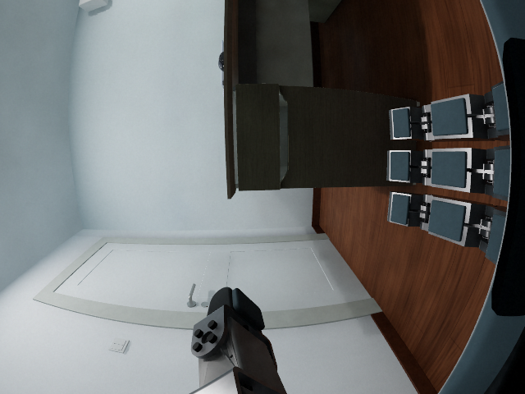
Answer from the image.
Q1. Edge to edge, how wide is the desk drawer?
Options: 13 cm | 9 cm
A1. 13 cm

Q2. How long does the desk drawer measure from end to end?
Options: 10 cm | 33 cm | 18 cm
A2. 33 cm

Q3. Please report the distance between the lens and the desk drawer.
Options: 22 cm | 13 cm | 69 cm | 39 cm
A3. 69 cm

